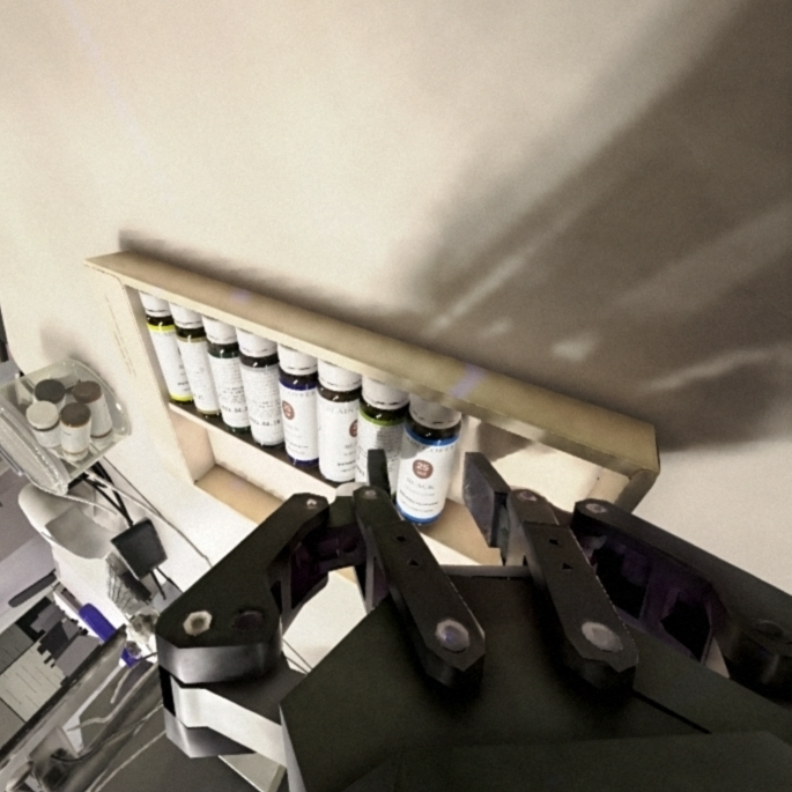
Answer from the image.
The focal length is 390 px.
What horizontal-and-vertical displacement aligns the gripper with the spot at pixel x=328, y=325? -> Left by 4.1 cm / up by 6.1 cm.
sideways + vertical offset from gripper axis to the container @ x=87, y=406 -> Left by 27.1 cm / down by 2.5 cm.
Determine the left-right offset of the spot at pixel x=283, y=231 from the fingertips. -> Left by 6.1 cm.
